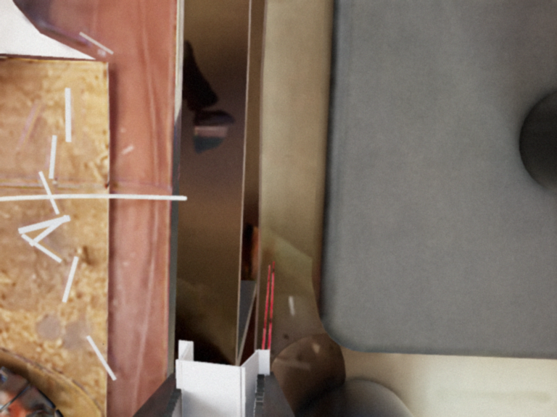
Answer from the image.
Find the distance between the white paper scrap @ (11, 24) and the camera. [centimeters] approx. 25 cm
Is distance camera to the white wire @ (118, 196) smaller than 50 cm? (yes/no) yes
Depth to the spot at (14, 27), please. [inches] approx. 10 in
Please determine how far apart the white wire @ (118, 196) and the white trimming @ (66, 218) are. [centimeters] approx. 2 cm
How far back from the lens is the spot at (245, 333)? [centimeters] approx. 79 cm
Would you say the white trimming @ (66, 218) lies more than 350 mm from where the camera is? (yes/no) no
